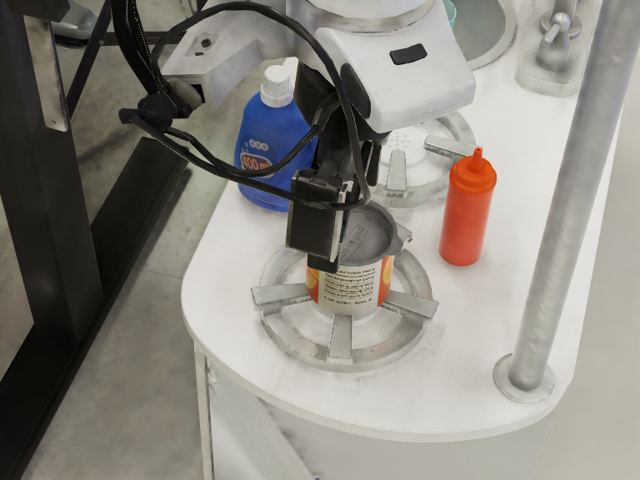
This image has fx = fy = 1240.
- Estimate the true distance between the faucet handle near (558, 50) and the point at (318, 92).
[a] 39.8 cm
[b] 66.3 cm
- a
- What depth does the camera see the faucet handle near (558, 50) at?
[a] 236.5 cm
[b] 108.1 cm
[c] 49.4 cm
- b
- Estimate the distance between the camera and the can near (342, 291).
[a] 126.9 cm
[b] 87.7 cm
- b
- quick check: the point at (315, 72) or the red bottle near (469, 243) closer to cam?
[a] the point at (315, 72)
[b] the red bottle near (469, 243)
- a
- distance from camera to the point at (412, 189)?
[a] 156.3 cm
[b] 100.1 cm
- b
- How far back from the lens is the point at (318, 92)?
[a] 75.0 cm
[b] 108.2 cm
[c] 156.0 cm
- a
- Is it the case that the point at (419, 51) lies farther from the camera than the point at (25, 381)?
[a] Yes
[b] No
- b
